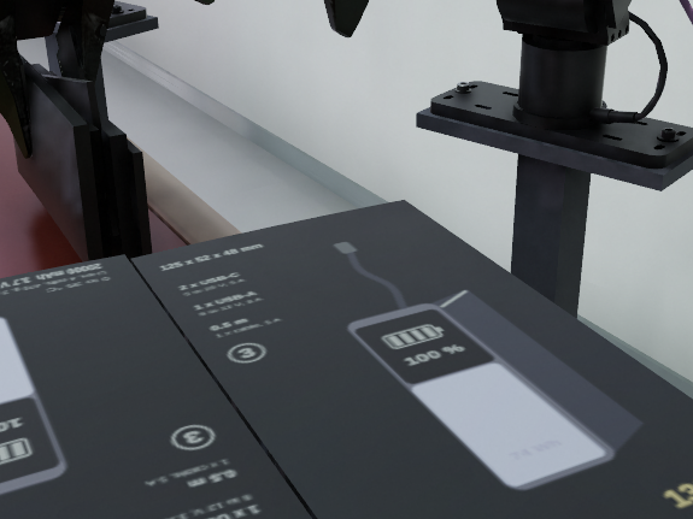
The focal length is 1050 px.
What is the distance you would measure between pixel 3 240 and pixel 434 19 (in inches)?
64.20

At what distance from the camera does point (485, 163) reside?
2164 millimetres

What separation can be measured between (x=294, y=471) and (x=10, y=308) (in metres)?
0.12

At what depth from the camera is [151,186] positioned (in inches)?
29.76

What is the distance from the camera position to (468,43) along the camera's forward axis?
6.928ft

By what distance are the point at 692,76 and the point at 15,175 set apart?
3.918ft

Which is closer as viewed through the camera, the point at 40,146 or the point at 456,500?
the point at 456,500

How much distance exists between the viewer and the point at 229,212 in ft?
8.63

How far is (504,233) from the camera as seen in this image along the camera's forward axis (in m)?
2.17

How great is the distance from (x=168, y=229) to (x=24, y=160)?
0.10 m

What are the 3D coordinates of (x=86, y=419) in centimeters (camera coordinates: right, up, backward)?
(-6.3, -3.9, -25.5)

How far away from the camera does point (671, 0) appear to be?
64.89 inches

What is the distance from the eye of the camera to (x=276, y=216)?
260.6 centimetres

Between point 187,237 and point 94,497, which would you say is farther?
point 187,237

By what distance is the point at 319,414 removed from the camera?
255 millimetres

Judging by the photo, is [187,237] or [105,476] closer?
[105,476]

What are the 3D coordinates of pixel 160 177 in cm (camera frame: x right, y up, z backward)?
(-13.7, 6.1, -77.9)
